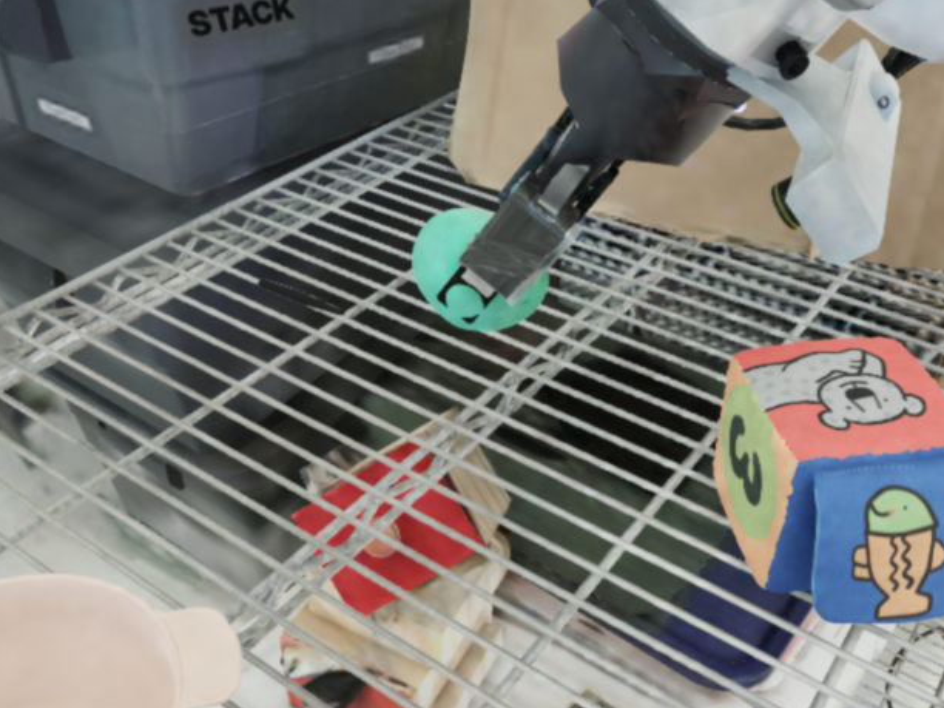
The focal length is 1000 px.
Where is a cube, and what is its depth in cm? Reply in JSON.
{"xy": [809, 485], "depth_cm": 38.9}
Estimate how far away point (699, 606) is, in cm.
85.9
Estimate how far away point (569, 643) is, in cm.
40.6
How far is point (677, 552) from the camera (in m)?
0.904
